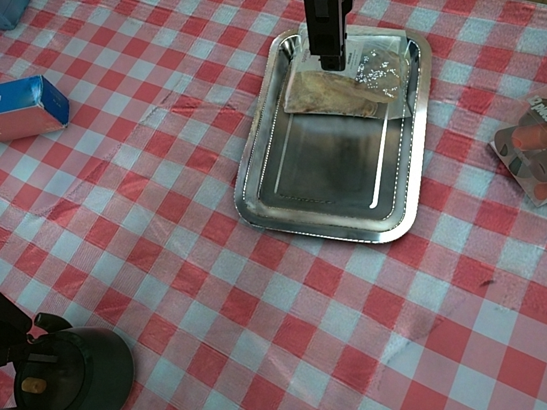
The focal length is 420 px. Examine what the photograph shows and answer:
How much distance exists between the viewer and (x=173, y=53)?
0.551 meters

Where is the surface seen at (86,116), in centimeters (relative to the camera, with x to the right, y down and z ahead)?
(-23.9, -11.4, 53.8)

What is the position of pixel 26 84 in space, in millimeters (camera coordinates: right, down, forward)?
(-296, -145, 506)

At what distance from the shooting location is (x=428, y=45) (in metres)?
0.462

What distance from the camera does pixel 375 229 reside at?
0.396 m

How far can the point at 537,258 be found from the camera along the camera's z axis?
1.232 feet

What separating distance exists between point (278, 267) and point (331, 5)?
9.41 inches

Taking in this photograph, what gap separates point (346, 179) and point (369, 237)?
0.239ft

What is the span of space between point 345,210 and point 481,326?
15.8cm

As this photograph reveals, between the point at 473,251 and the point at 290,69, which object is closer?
the point at 473,251

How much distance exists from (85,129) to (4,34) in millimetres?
251

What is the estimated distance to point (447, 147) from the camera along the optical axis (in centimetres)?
43.1

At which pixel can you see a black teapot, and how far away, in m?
(116, 357), 0.383 m

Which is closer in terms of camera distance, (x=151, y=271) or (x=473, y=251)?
(x=473, y=251)

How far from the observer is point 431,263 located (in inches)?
15.38

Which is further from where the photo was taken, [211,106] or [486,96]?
[211,106]

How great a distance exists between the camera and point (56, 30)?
0.611m

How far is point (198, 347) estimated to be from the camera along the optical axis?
1.319ft
